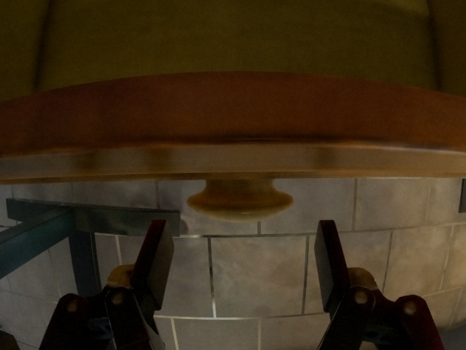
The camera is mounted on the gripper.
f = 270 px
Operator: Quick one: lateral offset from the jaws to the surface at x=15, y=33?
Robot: Estimate: 16 centimetres left.
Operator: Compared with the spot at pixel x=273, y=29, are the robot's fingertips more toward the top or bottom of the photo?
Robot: The robot's fingertips are closer to the bottom edge than the spot at pixel x=273, y=29.
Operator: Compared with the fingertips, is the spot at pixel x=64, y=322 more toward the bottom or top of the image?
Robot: The spot at pixel x=64, y=322 is nearer the bottom of the image than the fingertips.
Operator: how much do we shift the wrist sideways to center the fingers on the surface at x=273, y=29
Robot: I'd say 2 centimetres right.
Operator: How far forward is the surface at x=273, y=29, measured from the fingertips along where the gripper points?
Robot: Roughly 10 centimetres ahead of the tips.
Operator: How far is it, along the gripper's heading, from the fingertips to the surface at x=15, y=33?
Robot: Approx. 7 centimetres.
